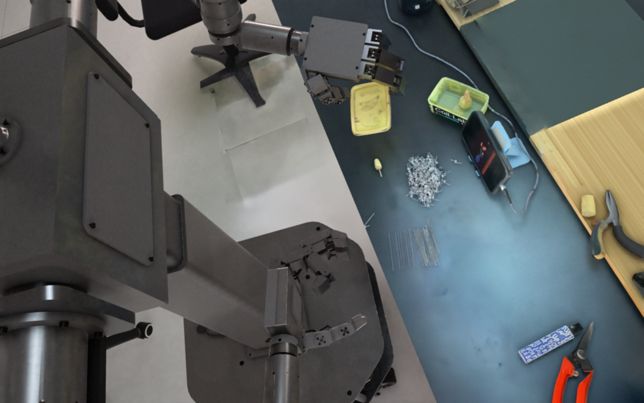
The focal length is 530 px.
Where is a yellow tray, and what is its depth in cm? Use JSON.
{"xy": [363, 103], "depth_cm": 103.2}
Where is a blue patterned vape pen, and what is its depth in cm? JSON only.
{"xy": [549, 340], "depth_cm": 84.9}
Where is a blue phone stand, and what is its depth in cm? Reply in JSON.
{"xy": [509, 151], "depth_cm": 98.1}
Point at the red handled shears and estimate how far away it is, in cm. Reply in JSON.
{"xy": [579, 352], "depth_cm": 82.9}
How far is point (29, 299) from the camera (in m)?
0.526
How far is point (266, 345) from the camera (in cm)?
138.5
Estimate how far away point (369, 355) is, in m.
1.334
